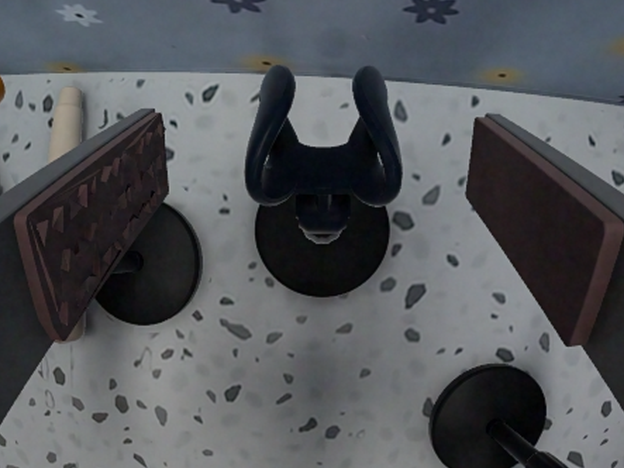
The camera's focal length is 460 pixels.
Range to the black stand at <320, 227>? 0.145 meters
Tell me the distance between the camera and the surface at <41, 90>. 0.403 meters
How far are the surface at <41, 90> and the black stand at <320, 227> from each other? 0.406 meters
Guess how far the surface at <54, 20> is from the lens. 0.299 meters
